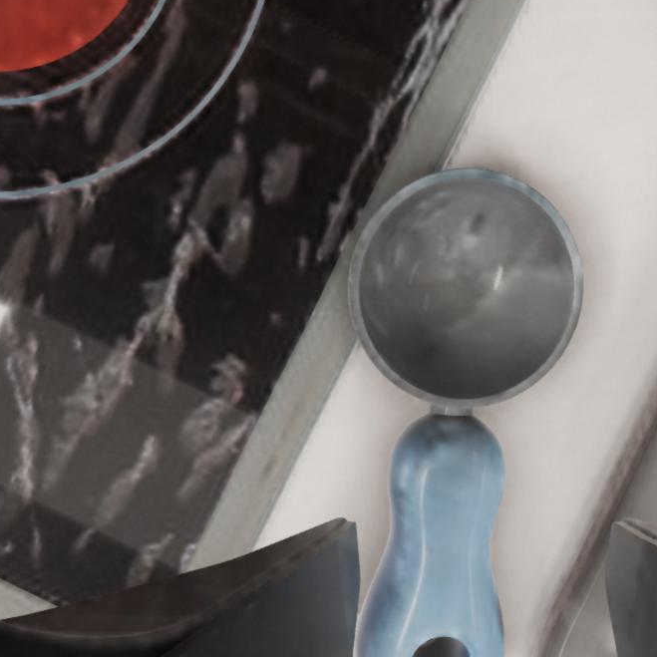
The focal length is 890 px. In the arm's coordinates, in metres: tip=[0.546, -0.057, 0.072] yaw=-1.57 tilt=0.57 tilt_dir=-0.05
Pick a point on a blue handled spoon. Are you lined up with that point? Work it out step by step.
Blue handled spoon: pixel (460, 283)
Spot straight below the gripper: (474, 509)
Gap right in the image ≈ -0.001 m
Gap up in the image ≈ 0.034 m
Image right, in the arm's axes = (cos(yaw), sin(yaw)) = (cos(-1.57), sin(-1.57)) = (0.001, -1.000)
Image up, in the arm's axes = (-sin(yaw), cos(yaw)) = (1.000, 0.001)
Move = gap right × image right + gap up × image up = -0.001 × (0.001, -1.000) + 0.034 × (1.000, 0.001) = (0.034, 0.001) m
Goal = tip + move = (0.546, -0.057) + (0.034, 0.001) = (0.580, -0.056) m
Length of the move = √(0.034² + 0.001²) = 0.034 m
Lined up (within 0.02 m)? 0.034 ≥ 0.02, so no
